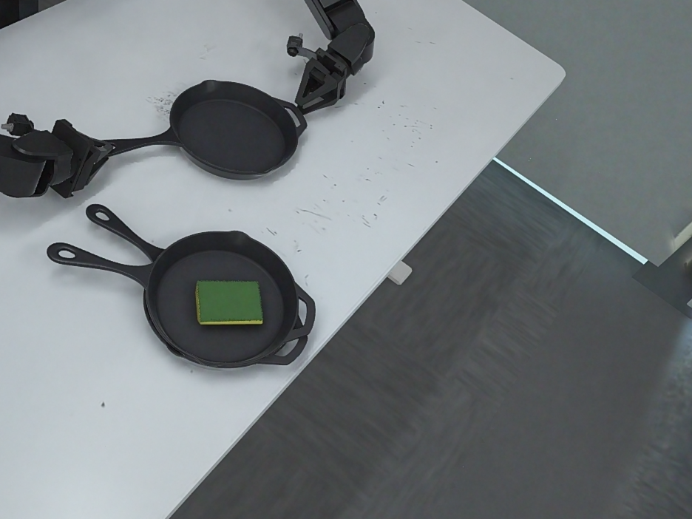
Along the camera's viewing axis, the point at column 223, row 354 is 43.8 inches out.
Measured point to point, the black cast iron frying pan at pixel column 234, row 126 and the point at column 186, row 273 are 13.8 inches apart.
The real-world distance between the point at column 20, row 7 and the yellow green sponge at pixel column 231, row 303 is approximately 31.0 inches.
